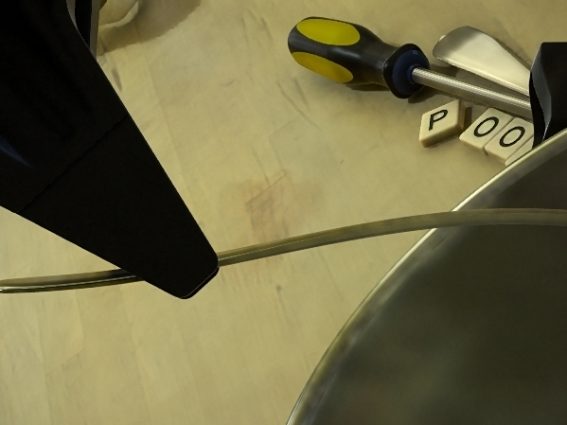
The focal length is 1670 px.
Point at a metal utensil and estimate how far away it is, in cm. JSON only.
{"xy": [467, 53], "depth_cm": 73.2}
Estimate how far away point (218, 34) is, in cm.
91.3
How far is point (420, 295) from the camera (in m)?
0.443
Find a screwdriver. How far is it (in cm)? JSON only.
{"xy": [332, 43], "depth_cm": 76.7}
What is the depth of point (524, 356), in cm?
46.0
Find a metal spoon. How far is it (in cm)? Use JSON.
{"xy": [561, 216], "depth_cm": 34.1}
